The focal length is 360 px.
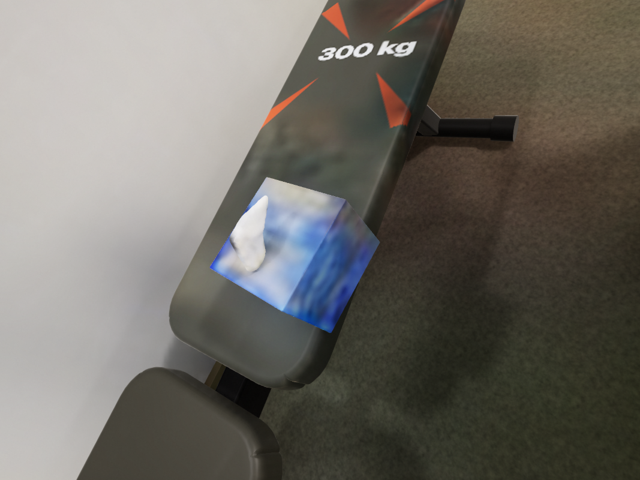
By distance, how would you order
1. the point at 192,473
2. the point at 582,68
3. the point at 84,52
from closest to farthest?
the point at 192,473 → the point at 84,52 → the point at 582,68

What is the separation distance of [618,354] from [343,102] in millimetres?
630

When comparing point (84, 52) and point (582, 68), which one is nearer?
point (84, 52)

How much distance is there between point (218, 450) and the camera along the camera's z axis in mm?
404

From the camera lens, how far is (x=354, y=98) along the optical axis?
1.804ft

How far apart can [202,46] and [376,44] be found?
30.4cm

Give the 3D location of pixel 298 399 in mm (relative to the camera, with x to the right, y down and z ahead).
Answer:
(-49, 370, 832)

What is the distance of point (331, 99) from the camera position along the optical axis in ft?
1.882

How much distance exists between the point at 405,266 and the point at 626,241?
16.68 inches

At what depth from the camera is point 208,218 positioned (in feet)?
2.403

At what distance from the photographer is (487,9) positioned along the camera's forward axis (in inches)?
42.69

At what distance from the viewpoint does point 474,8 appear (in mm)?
1113

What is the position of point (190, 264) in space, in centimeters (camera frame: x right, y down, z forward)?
(-20.0, 3.7, 55.9)

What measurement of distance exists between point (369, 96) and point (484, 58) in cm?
68.5

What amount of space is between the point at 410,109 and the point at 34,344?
2.137 feet

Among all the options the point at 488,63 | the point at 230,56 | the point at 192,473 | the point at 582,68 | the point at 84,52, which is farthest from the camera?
the point at 488,63

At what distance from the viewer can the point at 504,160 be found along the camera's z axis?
849 millimetres

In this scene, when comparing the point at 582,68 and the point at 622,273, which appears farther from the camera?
the point at 582,68

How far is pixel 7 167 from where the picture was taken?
0.472m

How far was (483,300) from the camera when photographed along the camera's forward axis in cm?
73.9

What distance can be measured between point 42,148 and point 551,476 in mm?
915

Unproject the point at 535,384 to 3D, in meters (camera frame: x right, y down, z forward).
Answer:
(0.390, 0.262, 0.638)

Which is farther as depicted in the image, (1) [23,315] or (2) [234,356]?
(1) [23,315]
